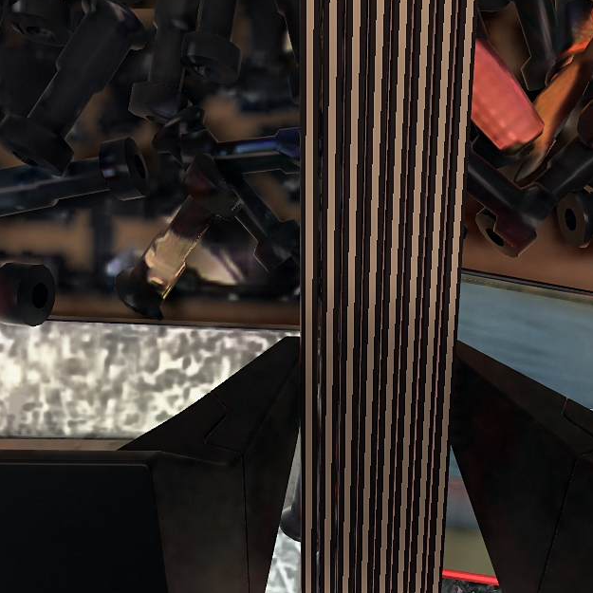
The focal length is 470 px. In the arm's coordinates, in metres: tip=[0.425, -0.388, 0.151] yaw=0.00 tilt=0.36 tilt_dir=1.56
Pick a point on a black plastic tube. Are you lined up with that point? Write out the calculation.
Black plastic tube: at (519, 204)
Spot straight below the gripper: (342, 321)
Error right in the picture ≈ 0.063 m
Error up in the picture ≈ 0.049 m
Picture right, in the arm's axes = (cos(yaw), sin(yaw)) = (cos(0.00), sin(0.00)) = (1.000, 0.000)
Picture up, in the arm's axes = (-sin(yaw), cos(yaw)) = (0.000, 1.000)
Move = error right × picture right + error up × picture up = 0.063 × (1.000, 0.000) + 0.049 × (0.000, 1.000) = (0.063, 0.049) m
Target = tip + move = (0.425, -0.388) + (0.063, 0.049) = (0.488, -0.339) m
Distance to move = √(0.063² + 0.049²) = 0.080 m
Lined up (within 0.02 m)? 0.080 ≥ 0.02, so no
